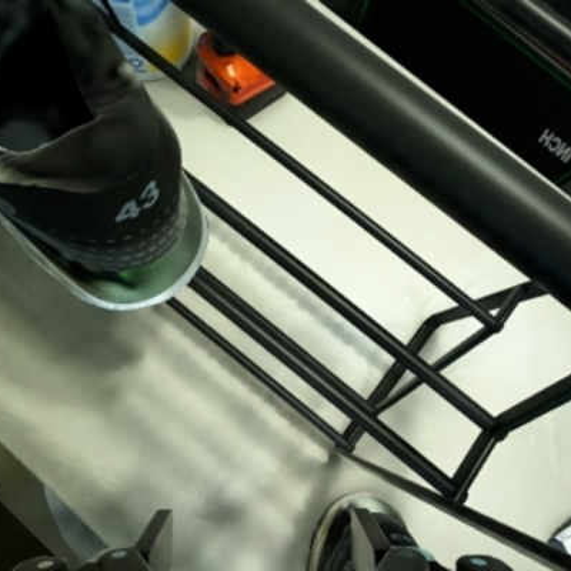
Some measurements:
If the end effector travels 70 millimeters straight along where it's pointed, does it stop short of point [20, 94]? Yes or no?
No.
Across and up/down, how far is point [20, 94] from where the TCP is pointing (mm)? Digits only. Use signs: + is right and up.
-128, 200
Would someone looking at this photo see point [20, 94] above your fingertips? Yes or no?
Yes.
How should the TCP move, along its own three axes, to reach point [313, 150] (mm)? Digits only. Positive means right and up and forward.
58, 285, 340
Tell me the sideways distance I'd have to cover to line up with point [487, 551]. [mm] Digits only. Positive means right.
222
